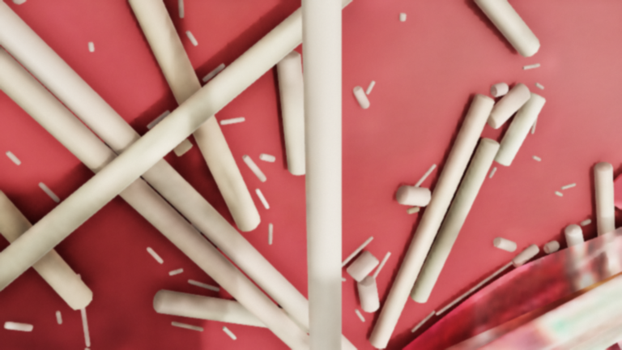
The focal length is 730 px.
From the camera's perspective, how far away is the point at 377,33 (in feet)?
0.485

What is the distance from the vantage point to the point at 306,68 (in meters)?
0.082

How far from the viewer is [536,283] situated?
0.205 metres

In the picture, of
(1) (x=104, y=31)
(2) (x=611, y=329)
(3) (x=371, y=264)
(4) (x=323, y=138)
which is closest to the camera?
(4) (x=323, y=138)

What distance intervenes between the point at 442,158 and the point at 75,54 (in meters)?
0.089

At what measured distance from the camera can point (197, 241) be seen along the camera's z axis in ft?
0.461

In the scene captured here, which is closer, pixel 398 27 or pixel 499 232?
pixel 398 27

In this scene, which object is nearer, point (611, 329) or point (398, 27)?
point (398, 27)

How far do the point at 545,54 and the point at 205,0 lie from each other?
88 mm

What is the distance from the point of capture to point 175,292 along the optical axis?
151 mm

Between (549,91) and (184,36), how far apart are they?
0.097 meters

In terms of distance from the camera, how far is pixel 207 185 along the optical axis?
14.5cm

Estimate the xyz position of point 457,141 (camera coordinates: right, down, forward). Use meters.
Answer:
(0.034, -0.008, 0.169)

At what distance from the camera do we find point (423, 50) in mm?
156

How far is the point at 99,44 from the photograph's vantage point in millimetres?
122

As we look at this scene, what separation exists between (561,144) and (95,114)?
0.124m

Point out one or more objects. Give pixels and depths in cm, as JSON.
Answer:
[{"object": "wooden stick", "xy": [320, 92], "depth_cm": 8.2}]

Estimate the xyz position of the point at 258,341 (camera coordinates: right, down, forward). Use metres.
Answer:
(-0.012, 0.039, 0.172)
